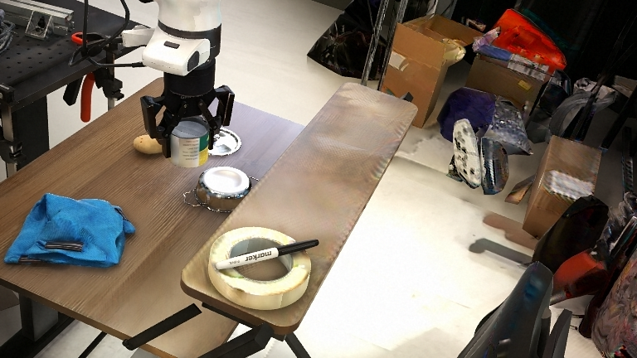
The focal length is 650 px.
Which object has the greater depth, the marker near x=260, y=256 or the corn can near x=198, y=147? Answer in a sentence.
The farther one is the corn can.
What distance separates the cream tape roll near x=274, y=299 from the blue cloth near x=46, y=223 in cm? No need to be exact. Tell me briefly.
About 40 cm, straight-line.
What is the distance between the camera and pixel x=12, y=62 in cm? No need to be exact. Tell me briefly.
Approximately 117 cm.
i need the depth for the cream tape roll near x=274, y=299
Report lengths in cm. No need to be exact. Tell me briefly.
Depth: 73 cm.
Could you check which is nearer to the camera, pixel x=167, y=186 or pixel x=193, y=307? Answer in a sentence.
Pretty sure it's pixel x=193, y=307.
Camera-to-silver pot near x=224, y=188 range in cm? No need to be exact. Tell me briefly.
106 cm from the camera.
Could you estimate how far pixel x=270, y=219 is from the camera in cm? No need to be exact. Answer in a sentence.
It's about 87 cm away.
